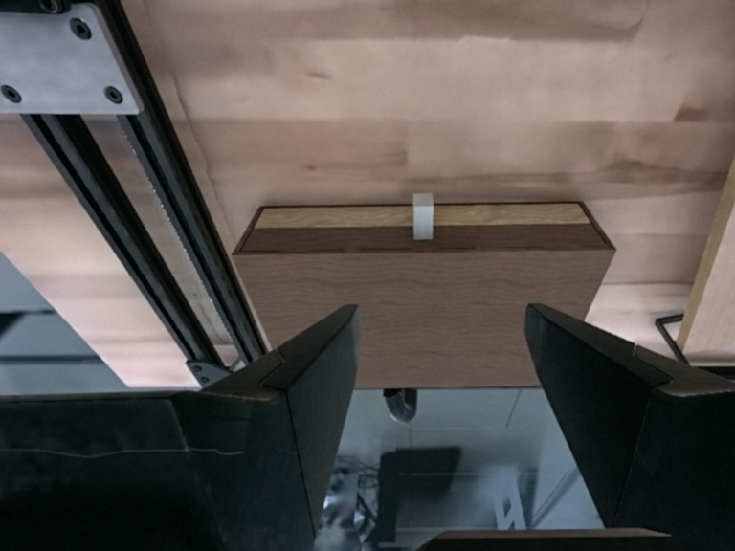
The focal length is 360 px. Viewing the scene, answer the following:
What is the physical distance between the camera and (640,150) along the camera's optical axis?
0.225 m

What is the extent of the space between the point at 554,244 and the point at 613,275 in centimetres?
13.0

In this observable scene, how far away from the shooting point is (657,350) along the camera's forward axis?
361 mm

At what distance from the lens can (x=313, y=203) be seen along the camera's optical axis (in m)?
0.280

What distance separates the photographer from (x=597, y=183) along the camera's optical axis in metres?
0.244

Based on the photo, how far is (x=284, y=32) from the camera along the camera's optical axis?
20.9cm

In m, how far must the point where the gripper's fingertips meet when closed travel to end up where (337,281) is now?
0.147

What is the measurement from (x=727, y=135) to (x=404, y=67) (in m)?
0.219

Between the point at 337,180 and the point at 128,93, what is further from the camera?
the point at 337,180

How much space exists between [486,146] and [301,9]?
133mm

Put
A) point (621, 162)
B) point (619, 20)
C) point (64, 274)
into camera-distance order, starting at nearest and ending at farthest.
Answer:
1. point (619, 20)
2. point (621, 162)
3. point (64, 274)

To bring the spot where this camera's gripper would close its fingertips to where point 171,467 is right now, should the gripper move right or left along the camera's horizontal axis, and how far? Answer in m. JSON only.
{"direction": "left", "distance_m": 0.044}

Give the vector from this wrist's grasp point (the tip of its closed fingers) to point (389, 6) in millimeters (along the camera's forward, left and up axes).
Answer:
(85, 11, 158)

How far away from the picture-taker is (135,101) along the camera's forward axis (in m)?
0.219

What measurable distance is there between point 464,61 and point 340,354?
19.7 centimetres

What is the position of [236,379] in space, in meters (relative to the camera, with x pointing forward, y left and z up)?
(0.067, 0.022, -0.018)

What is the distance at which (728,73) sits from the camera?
0.190 metres

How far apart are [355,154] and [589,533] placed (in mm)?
251

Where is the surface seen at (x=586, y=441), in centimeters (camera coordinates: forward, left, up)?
(7.3, -4.7, -3.6)

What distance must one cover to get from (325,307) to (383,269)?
56 mm

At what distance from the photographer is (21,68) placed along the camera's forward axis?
0.214 meters

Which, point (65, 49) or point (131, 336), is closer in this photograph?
point (65, 49)

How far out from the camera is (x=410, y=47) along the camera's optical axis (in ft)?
0.672

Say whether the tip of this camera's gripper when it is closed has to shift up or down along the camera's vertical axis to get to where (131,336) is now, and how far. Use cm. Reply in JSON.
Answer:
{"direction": "down", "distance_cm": 4.8}

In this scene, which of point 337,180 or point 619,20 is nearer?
point 619,20

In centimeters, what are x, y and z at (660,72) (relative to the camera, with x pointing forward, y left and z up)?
(19.5, -17.5, 12.1)

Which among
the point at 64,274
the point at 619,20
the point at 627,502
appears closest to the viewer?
the point at 627,502
